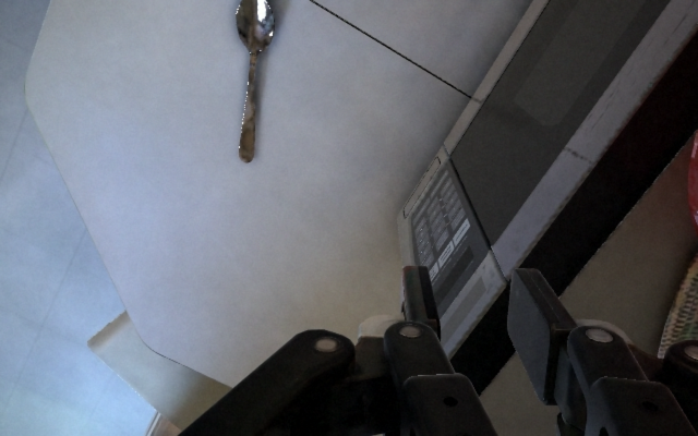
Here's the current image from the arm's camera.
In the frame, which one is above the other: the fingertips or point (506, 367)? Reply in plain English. The fingertips appear above point (506, 367) in the frame.
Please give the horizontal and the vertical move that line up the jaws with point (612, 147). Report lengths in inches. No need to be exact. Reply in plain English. In the wrist camera view, aligning the jaws with point (612, 147) takes a move of 3 inches right and 1 inch up.
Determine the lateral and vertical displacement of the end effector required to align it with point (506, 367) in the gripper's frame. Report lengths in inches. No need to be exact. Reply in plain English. To center point (506, 367) on the tool axis, the gripper moves 2 inches right and 4 inches down.
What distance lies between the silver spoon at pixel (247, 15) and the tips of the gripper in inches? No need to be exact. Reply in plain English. The distance from the fingertips to the silver spoon at pixel (247, 15) is 17 inches.
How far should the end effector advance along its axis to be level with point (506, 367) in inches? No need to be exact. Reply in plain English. The forward distance from the fingertips along the tool axis to point (506, 367) is 5 inches.
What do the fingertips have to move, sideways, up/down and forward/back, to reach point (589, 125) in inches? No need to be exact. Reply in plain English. The hand-frame displacement from the fingertips to point (589, 125) is 3 inches right, 1 inch up and 5 inches forward.
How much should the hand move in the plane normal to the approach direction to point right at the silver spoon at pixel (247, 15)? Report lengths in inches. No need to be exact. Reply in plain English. To center the silver spoon at pixel (247, 15) on the tool axis, the gripper moves 6 inches left and 4 inches up.
